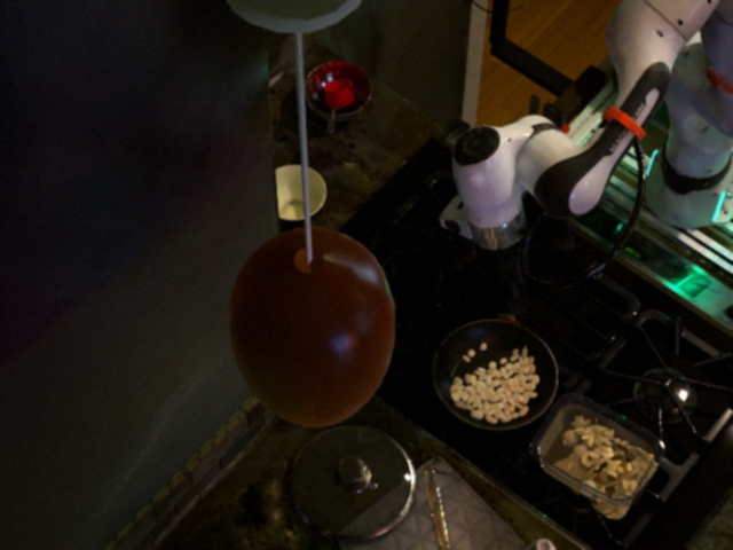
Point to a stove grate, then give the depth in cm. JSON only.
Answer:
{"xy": [505, 458], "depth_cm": 266.8}

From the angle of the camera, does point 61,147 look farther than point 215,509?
No

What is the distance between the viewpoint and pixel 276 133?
10.025ft

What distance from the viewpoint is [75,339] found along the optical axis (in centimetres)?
189.8

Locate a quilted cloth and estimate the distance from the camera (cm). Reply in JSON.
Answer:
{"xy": [474, 512], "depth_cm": 248.3}

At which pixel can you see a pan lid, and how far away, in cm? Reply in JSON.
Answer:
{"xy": [367, 473], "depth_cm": 248.8}

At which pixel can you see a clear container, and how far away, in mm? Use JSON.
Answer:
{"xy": [556, 423], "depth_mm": 2651}

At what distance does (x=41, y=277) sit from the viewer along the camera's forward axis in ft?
5.758

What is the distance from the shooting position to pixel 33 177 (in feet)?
5.345

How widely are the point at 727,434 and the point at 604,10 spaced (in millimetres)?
1885

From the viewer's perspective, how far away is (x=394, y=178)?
300.5 centimetres

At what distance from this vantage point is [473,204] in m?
2.419

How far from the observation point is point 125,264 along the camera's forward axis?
74.49 inches

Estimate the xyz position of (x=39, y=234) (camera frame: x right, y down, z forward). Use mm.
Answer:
(-330, -41, 1700)

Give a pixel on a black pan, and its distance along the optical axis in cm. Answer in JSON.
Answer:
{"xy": [496, 334], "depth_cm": 276.0}

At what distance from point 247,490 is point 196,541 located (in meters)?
0.108

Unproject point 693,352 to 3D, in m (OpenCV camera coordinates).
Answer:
(0.549, 0.130, 2.827)

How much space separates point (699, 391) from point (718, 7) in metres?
0.670

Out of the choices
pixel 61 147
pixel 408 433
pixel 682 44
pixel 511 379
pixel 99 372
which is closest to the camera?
pixel 61 147

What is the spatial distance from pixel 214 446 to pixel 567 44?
2.204 meters

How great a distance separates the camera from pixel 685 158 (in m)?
2.880

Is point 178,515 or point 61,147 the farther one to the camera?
point 178,515
